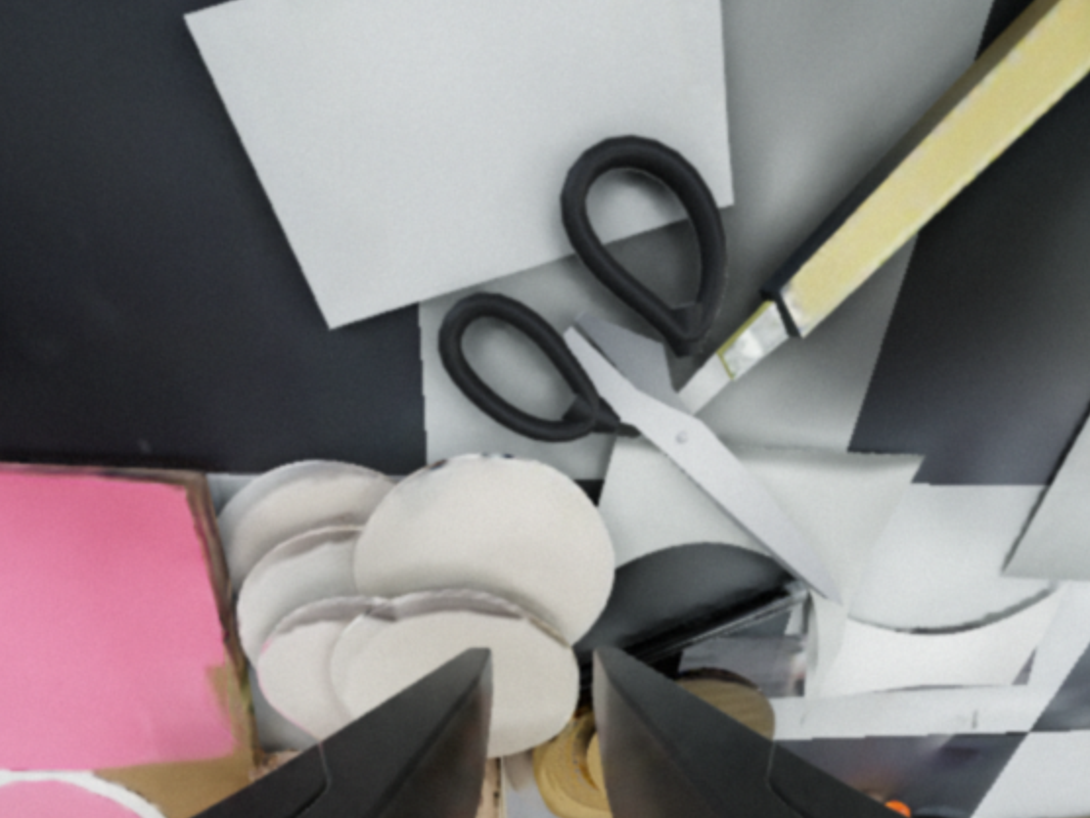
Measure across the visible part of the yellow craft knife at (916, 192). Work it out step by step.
Real size: about 2.0 cm
Edges: (883, 156), (935, 213)
Apparent size = sqrt((935 - 883)^2 + (213 - 156)^2) = 77 px
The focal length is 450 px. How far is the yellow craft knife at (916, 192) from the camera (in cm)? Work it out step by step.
Distance from the camera = focal length * real size / apparent size = 450 * 2.0 / 77 = 11.7 cm
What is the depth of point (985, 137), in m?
0.11
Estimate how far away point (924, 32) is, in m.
0.11
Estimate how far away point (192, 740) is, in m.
0.17
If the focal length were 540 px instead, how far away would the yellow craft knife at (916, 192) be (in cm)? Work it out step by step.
Distance from the camera = focal length * real size / apparent size = 540 * 2.0 / 77 = 14.0 cm
